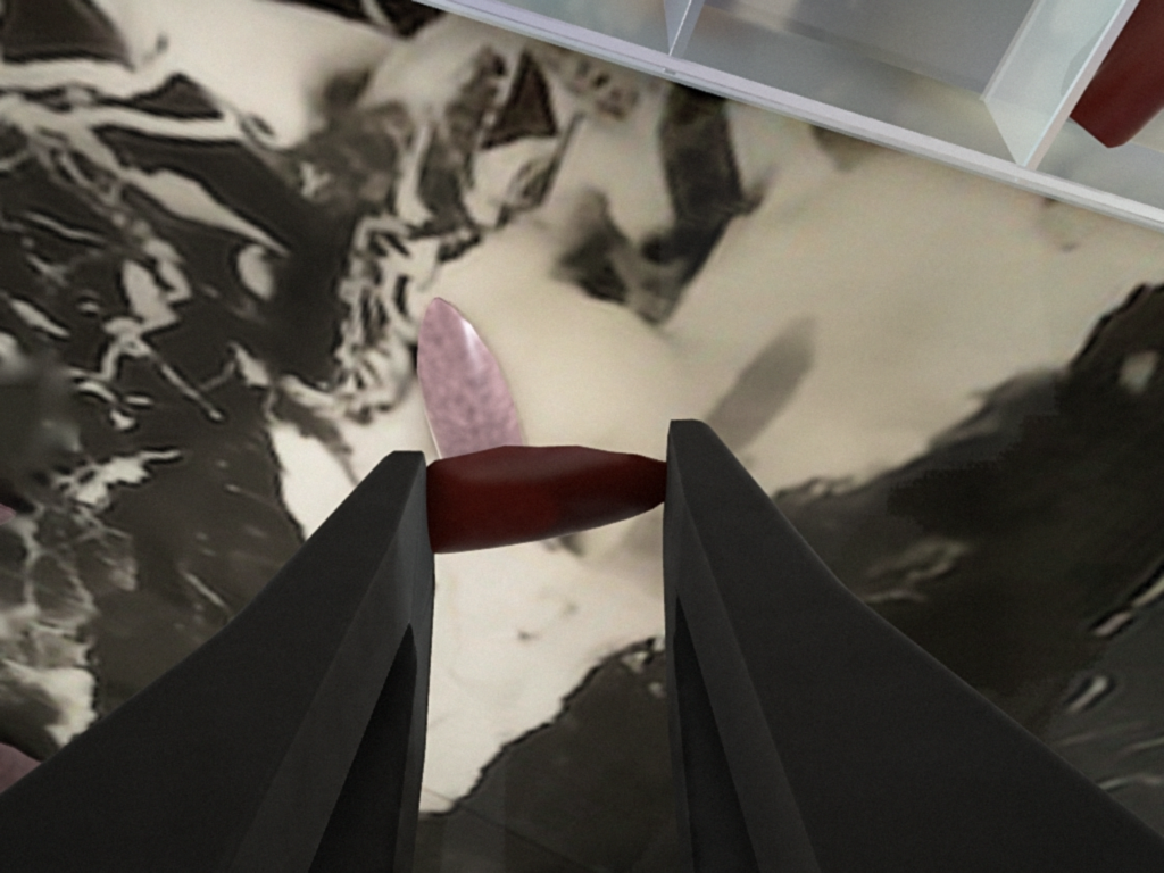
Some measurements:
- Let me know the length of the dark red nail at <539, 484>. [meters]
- I'd guess 0.021m.
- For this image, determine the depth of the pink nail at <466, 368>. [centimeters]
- 14.5cm.
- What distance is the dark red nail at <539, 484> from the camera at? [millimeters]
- Roughly 108mm from the viewpoint.
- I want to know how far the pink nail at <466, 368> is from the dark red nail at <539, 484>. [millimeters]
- They're about 40mm apart.
